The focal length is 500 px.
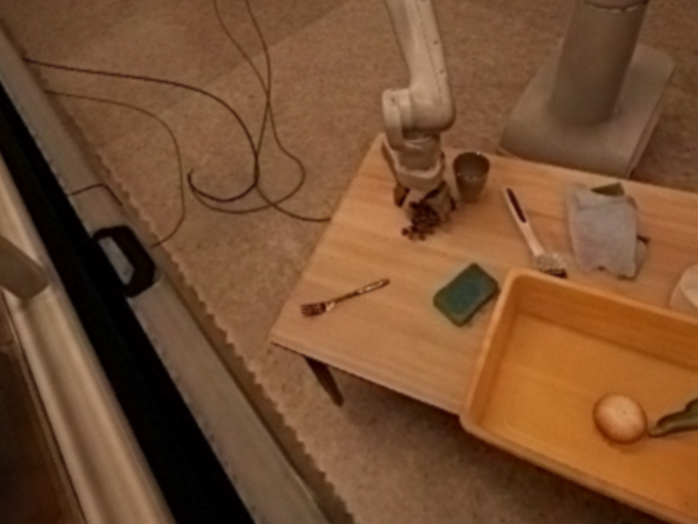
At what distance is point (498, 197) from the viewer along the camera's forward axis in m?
1.088

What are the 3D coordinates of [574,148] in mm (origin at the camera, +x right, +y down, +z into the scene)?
(624, -317, 1365)

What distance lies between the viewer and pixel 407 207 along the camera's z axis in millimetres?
1114

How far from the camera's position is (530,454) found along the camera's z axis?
70.4cm

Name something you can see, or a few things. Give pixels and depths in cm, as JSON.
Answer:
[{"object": "orange plastic bin", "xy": [521, 363], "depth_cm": 89.4}, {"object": "scrub brush", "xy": [539, 265], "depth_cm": 95.1}]

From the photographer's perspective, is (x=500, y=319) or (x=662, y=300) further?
(x=662, y=300)

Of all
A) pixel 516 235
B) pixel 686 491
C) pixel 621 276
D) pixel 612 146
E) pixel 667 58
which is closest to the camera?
pixel 686 491

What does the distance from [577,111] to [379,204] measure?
608mm

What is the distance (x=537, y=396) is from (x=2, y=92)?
6.049 ft

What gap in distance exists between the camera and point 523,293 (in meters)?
0.881

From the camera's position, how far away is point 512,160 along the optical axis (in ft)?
3.722

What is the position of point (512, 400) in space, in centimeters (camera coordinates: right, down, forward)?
(27.4, 22.6, 86.6)

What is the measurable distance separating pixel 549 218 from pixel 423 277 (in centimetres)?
29.4

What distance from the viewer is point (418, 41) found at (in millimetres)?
807

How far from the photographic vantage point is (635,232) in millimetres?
935

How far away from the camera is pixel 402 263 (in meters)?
1.042

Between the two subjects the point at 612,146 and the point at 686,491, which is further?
the point at 612,146

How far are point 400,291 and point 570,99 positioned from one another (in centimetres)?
71.8
